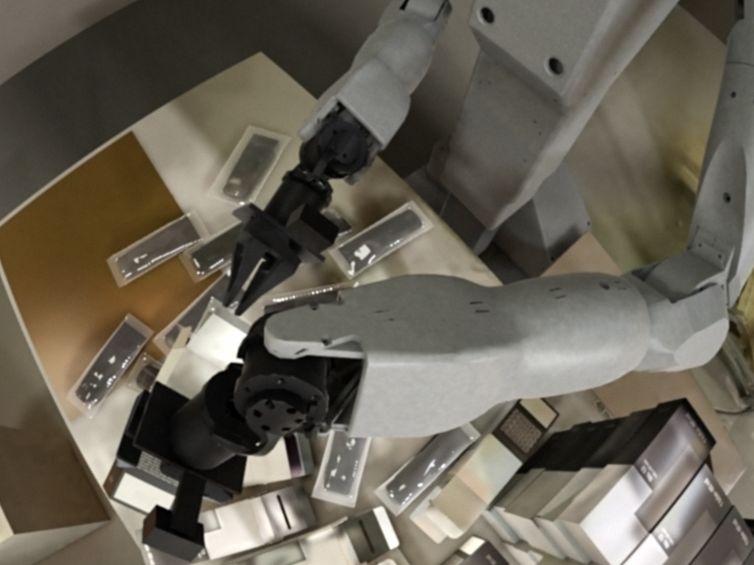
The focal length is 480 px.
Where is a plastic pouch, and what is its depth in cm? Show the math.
Location: (339, 489)
Edge pixels: (322, 462), (361, 472)
Size in pixels = √((361 − 322)² + (472 − 462)²) = 40 px
Actual size ≈ 5.5 cm
Depth = focal length × actual size / size in pixels = 480 × 5.5 / 40 = 66.0 cm
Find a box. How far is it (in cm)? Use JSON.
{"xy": [613, 532], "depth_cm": 34.3}
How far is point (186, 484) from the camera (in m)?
0.340
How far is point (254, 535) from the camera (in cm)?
56.9
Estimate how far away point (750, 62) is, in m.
0.303
